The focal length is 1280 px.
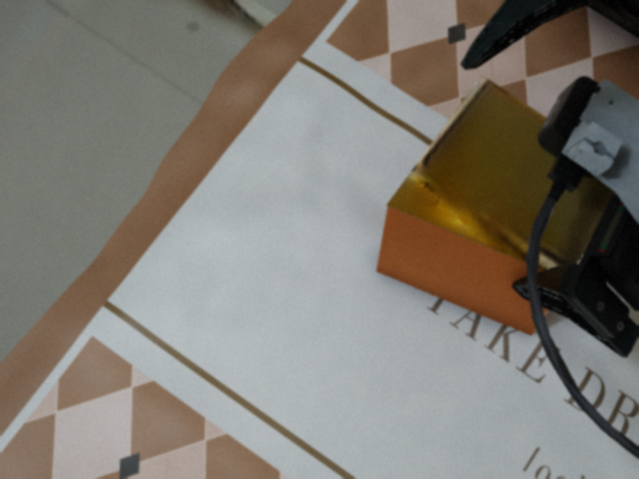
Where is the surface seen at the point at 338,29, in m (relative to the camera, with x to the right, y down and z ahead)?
(0.014, -0.155, 0.940)

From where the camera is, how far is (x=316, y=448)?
844mm

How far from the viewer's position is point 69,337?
33.97 inches

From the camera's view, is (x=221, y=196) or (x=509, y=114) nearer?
(x=509, y=114)

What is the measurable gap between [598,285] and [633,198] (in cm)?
5.6

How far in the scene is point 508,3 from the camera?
0.521 m

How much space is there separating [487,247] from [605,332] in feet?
0.292

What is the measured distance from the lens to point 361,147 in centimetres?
90.9

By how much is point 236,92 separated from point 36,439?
0.283 metres

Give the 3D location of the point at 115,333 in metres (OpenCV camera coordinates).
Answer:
(-0.138, 0.064, 0.864)

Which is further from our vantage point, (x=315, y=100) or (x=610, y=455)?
(x=315, y=100)

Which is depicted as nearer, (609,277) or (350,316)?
(609,277)

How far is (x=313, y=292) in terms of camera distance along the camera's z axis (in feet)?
2.871

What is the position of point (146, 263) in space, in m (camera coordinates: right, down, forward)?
(-0.119, 0.017, 0.879)

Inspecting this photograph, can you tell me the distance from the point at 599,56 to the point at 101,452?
45.4 cm

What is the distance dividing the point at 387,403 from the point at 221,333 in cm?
12.1

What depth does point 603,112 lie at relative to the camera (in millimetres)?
693

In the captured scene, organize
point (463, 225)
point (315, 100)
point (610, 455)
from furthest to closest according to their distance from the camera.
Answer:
point (315, 100) > point (610, 455) > point (463, 225)

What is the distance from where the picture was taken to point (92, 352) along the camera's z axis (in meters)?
0.860

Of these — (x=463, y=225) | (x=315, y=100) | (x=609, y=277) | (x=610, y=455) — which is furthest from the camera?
(x=315, y=100)

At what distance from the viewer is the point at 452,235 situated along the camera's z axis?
0.771 meters

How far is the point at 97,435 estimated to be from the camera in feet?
2.768

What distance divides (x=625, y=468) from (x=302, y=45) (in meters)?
0.375
